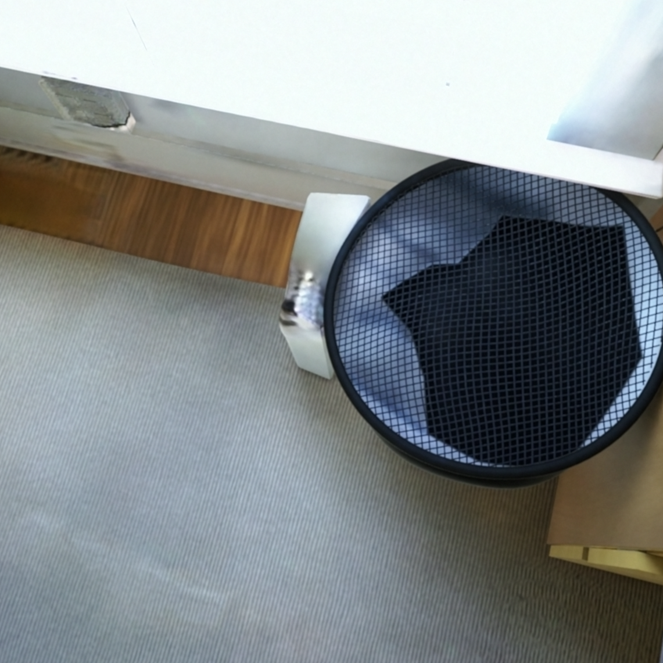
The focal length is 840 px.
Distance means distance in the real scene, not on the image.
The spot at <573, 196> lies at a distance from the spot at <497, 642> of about 2 feet.
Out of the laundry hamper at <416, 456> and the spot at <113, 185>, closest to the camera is the laundry hamper at <416, 456>.
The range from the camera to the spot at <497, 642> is 4 feet.
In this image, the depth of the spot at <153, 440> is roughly 5 feet.
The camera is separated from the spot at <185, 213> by 5 feet.
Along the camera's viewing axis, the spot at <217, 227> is 5 feet out.
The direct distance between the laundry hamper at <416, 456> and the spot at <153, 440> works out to 2 feet.
